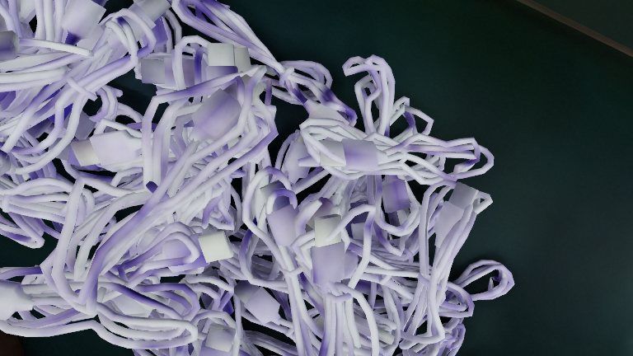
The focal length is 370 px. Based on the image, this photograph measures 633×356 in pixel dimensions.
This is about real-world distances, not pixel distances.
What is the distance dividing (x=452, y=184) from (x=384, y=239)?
46 millimetres

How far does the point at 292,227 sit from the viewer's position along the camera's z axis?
15.7cm

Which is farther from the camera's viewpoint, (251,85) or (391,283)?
(391,283)

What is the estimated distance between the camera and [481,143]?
0.224 m

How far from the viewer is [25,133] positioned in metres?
0.177

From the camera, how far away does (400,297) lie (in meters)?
0.205

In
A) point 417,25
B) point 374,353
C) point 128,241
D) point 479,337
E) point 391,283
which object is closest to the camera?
point 128,241

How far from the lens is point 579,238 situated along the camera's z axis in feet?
0.780

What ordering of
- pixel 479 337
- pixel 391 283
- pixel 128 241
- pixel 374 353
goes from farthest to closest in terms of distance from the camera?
pixel 479 337
pixel 391 283
pixel 374 353
pixel 128 241

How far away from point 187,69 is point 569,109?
22.4 centimetres

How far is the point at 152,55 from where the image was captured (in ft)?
0.615

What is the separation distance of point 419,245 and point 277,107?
10.9cm

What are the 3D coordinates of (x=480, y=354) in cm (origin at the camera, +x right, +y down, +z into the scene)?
(10.9, 11.8, 24.4)

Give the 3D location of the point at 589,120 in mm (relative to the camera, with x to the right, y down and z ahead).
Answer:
(169, -35, 227)

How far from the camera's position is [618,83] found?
225mm

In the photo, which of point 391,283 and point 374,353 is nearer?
point 374,353

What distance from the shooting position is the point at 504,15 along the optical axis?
8.42 inches

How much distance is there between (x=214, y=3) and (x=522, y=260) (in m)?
0.238

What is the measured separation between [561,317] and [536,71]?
0.162 metres

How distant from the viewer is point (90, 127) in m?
0.173

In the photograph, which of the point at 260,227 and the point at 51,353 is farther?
the point at 51,353

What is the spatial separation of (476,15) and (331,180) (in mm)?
128

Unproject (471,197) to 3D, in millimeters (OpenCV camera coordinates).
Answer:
(72, 9, 171)
